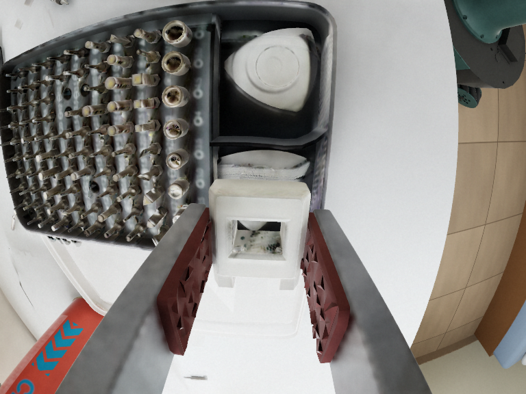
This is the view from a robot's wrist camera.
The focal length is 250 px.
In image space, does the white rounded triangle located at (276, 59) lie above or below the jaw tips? Above.
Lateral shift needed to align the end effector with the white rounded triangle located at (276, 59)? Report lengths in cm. 0.6 centimeters to the right.
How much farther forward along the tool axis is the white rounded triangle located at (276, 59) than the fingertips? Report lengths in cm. Around 2.7 centimeters.
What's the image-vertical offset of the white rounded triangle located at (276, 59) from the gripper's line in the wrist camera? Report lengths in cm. 5.6 centimeters up.
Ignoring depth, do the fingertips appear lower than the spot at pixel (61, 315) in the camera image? No.
